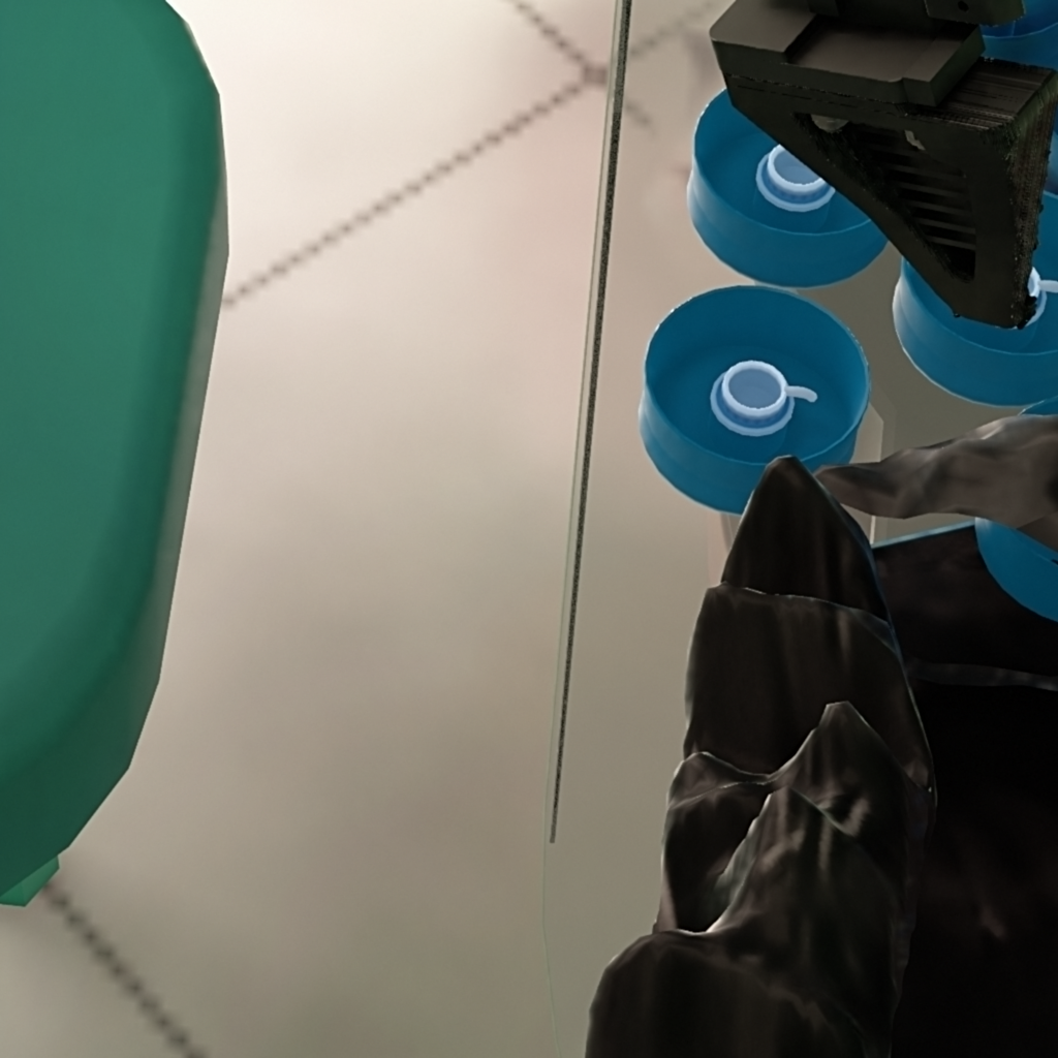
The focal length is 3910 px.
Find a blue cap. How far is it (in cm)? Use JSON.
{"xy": [761, 385], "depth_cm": 99.2}
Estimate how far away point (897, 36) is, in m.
0.752
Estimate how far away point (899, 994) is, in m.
0.825
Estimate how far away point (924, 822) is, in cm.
86.6
